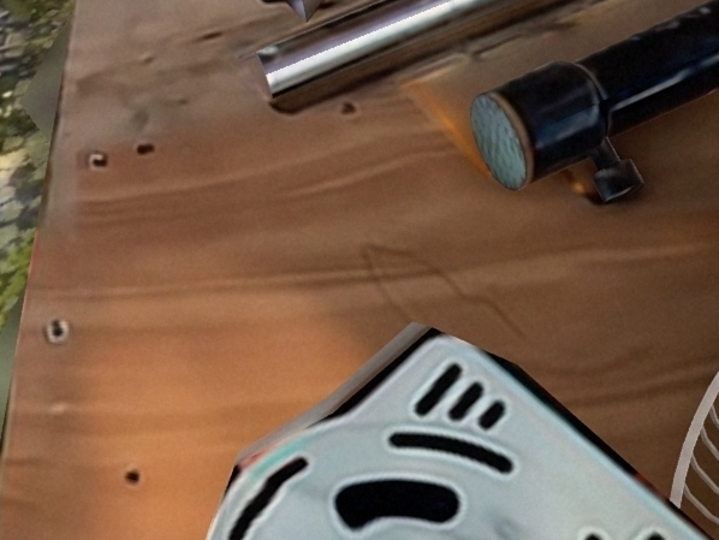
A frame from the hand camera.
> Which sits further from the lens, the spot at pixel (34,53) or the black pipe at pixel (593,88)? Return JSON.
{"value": "spot at pixel (34,53)"}
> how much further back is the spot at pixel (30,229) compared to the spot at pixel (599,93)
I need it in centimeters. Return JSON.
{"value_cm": 79.9}
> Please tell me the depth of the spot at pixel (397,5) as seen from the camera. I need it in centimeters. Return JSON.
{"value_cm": 47.7}
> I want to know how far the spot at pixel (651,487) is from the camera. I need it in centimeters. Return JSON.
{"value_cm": 21.1}
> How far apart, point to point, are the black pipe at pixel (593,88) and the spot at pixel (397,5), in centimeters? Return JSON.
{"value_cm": 13.7}
